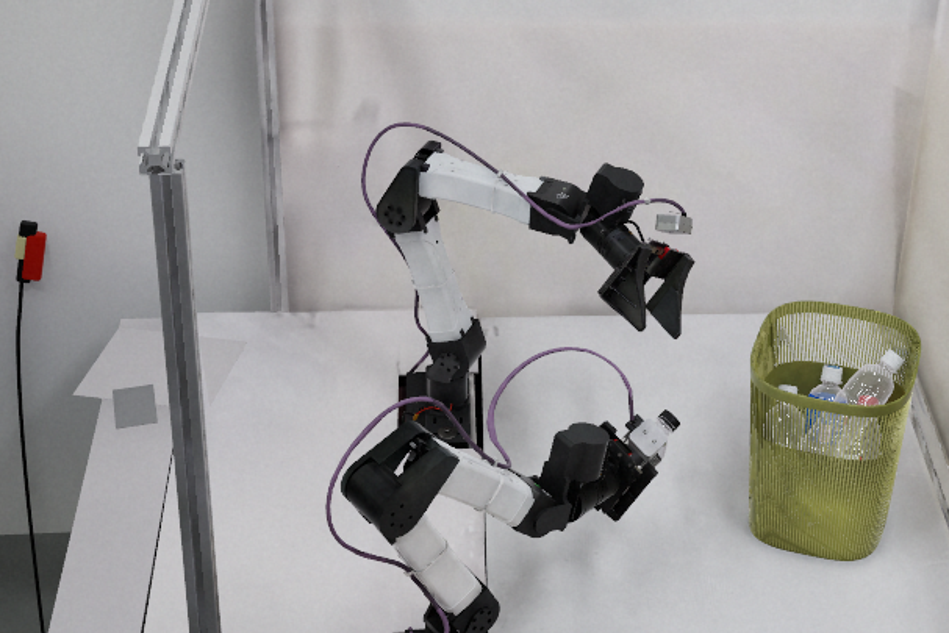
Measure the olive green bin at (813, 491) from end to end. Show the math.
Actual size ≈ 37.5 cm
Opposite edges: (795, 553), (845, 305)
Size in pixels = √((845 - 795)² + (553 - 305)²) = 253 px
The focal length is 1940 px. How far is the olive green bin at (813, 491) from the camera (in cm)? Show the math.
Depth = focal length × actual size / size in pixels = 1940 × 37.5 / 253 = 287.5 cm
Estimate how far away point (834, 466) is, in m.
2.778
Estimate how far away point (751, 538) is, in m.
2.909
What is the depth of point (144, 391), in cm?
311.9
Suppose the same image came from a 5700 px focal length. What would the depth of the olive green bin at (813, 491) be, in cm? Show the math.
Depth = focal length × actual size / size in pixels = 5700 × 37.5 / 253 = 844.9 cm
